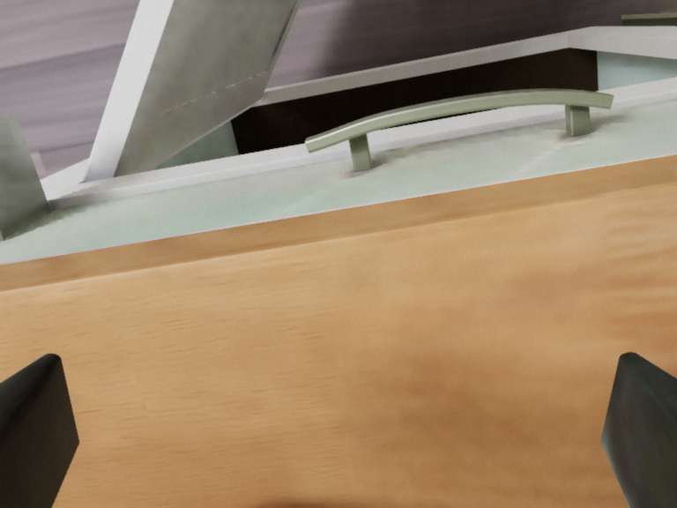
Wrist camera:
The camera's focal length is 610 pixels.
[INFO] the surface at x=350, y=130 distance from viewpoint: 0.277 m
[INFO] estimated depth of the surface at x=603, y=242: 0.137 m
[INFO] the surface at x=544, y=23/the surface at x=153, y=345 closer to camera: the surface at x=153, y=345
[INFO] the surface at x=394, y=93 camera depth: 0.916 m
